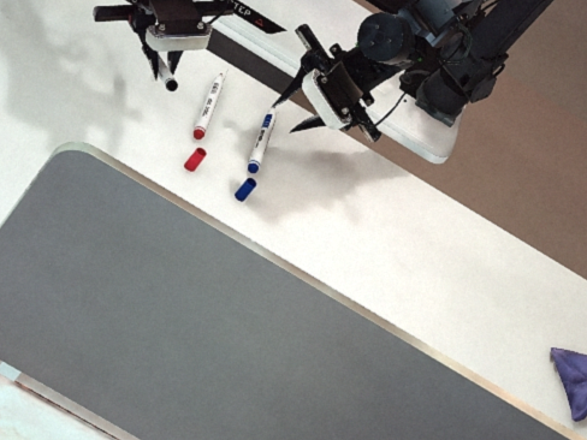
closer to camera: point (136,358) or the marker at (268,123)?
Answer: Point (136,358)
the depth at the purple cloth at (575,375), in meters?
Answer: 3.64 m
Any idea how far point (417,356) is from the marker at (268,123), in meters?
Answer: 0.71 m
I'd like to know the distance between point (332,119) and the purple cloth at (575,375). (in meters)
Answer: 0.49 m
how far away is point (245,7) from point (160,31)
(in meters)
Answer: 0.48 m
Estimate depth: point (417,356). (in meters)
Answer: 3.00 m
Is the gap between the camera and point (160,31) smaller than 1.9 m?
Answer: Nope
